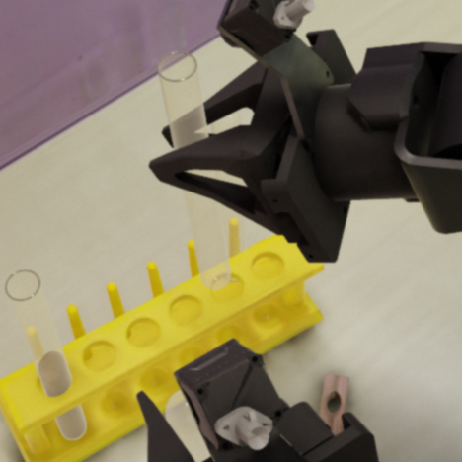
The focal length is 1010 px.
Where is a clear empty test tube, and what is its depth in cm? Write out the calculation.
Location: (171, 69)
Edges: (165, 102), (202, 95)
Size in the image = sqrt((202 - 165)^2 + (102 - 95)^2) = 38 px
Actual size ≈ 1.9 cm
Distance from the camera = focal length * actual size / size in the image = 1010 * 1.9 / 38 = 50.5 cm
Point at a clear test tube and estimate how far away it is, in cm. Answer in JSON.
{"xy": [33, 322], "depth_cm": 57.2}
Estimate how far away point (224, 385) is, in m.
0.329
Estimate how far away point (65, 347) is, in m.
0.666
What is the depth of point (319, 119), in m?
0.473
